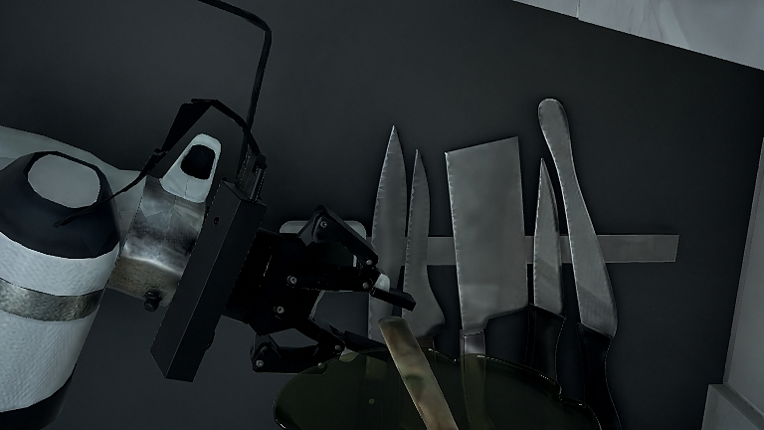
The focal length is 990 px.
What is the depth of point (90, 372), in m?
0.902
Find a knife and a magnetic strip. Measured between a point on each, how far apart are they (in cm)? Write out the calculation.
Knife: at (427, 322), depth ≈ 94.0 cm
Magnetic strip: at (632, 247), depth ≈ 96.0 cm
Gap across the image ≈ 21.2 cm
Depth gap = 96.0 - 94.0 = 2.0 cm
Distance = √(gap across the image² + depth gap²) = √(21.2² + 2.0²) = 21.3 cm
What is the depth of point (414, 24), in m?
0.863
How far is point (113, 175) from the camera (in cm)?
69.6
